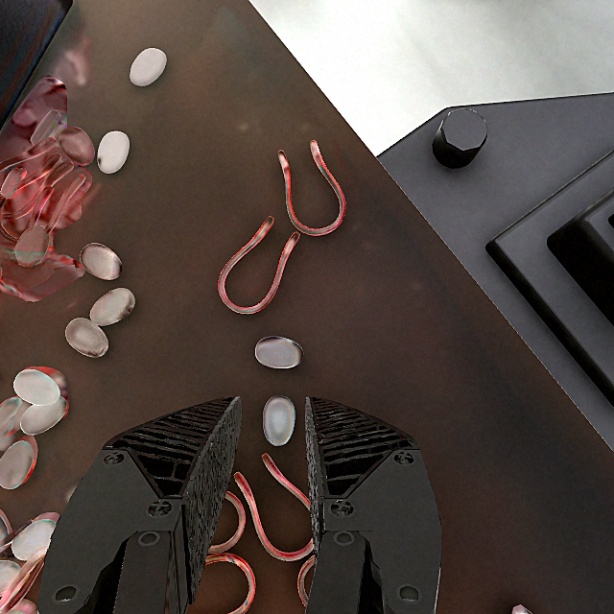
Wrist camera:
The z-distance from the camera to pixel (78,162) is 211 millimeters.
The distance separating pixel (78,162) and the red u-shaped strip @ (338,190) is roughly 104 millimeters.
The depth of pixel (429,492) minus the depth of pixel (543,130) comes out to -531 millimeters.
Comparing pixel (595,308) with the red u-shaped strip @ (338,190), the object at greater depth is pixel (595,308).
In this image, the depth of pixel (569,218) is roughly 596 millimeters.
